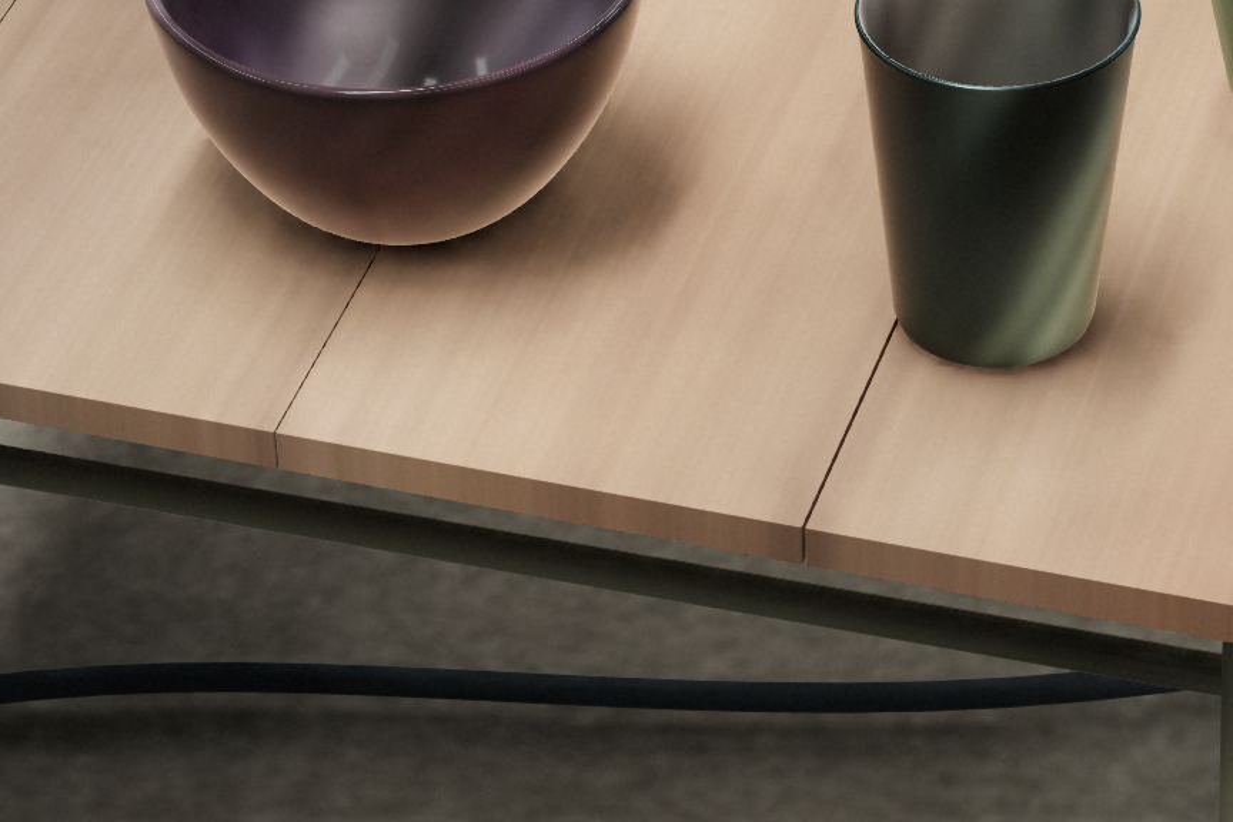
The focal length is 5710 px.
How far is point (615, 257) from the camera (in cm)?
159.5
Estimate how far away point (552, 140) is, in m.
1.566
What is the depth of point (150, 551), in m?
2.223
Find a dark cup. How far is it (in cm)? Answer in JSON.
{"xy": [961, 77], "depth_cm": 155.5}
